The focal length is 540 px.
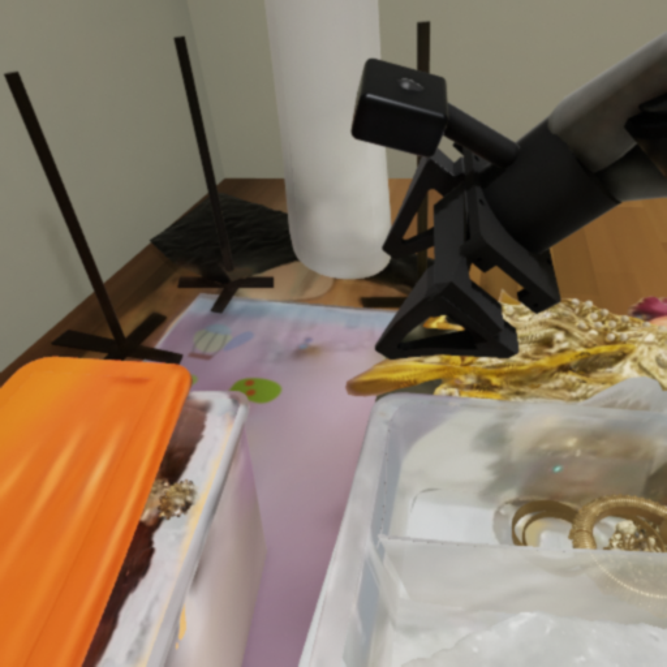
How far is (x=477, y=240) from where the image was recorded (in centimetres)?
25.5

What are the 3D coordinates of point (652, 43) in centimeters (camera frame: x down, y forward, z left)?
(-11.0, 20.5, -12.1)

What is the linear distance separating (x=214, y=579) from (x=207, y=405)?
23.7cm

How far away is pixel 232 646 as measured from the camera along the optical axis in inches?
29.12

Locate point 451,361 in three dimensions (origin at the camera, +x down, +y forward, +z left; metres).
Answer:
(0.029, 0.554, -0.121)

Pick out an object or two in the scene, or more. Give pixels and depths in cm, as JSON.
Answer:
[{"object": "gold bangle", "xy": [654, 512], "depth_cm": 45.1}, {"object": "black stand", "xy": [128, 345], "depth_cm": 149.0}]

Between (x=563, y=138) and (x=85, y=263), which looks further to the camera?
(x=85, y=263)

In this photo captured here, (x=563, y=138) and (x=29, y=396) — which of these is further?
(x=29, y=396)

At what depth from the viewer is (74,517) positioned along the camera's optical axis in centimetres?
58.8

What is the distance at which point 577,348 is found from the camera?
48.4 centimetres

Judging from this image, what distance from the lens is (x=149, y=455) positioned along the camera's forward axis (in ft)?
2.149

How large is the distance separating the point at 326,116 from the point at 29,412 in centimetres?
66.5

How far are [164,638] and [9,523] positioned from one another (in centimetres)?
23.8

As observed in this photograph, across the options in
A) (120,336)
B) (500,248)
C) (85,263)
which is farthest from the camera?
(120,336)

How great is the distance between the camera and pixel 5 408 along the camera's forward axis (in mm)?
762

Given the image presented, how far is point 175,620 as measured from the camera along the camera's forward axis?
0.509 m

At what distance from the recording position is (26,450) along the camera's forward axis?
2.248ft

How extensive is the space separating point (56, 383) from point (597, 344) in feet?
2.361
